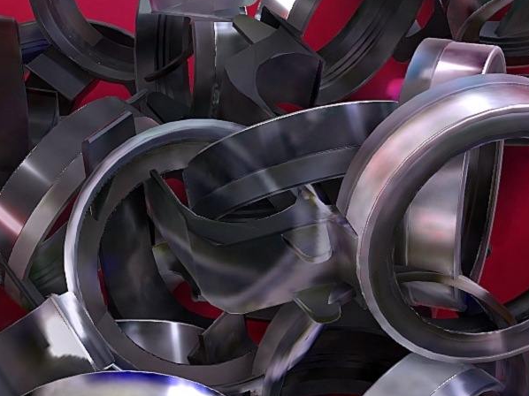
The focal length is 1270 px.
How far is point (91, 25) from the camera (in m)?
0.507
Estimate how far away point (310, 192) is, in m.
0.322
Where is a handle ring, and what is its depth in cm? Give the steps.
Position in the image: (359, 244)
Edges: (371, 133), (438, 360)
Size in pixels = √((438 - 371)² + (360 - 133)²) = 237 px
Actual size ≈ 6.1 cm
Distance = focal length · actual size / size in pixels = 1270 · 6.1 / 237 = 32.7 cm
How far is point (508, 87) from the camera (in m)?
0.301
